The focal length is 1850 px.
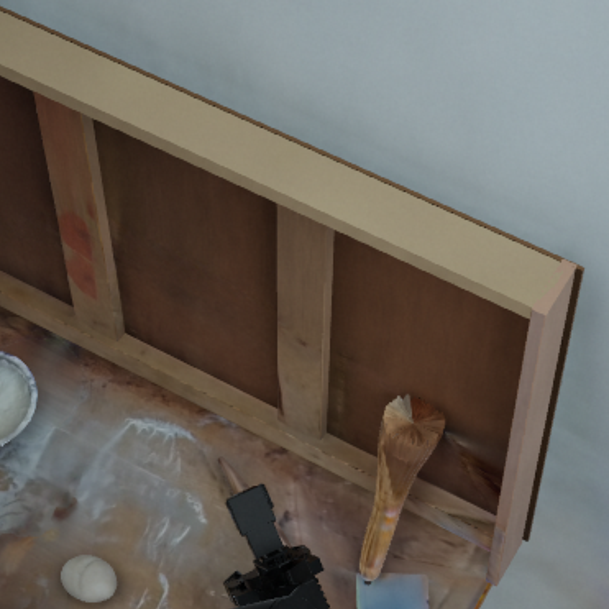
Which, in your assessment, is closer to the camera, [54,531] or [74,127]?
[74,127]

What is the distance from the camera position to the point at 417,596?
2313mm

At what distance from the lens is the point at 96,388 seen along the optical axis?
98.01 inches

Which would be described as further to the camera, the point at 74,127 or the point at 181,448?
the point at 181,448

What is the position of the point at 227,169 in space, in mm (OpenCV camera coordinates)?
(-79, -139, 1906)

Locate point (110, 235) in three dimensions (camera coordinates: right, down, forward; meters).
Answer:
(-0.236, -0.084, 2.259)

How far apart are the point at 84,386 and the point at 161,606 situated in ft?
1.102

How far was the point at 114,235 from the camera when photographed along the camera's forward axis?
225.5 cm

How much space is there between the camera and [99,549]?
2370mm

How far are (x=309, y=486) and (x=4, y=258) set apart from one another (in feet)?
1.649

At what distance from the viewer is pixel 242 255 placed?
7.000 ft

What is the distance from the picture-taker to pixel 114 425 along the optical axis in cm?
245.9

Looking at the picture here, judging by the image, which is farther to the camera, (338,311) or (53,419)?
(53,419)

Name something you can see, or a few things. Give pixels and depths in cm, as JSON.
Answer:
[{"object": "brown brush", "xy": [411, 444], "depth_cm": 211.0}]

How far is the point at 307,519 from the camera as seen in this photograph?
237.7cm

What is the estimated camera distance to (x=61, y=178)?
7.169ft

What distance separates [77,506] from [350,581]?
368mm

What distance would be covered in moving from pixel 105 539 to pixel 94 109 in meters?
0.659
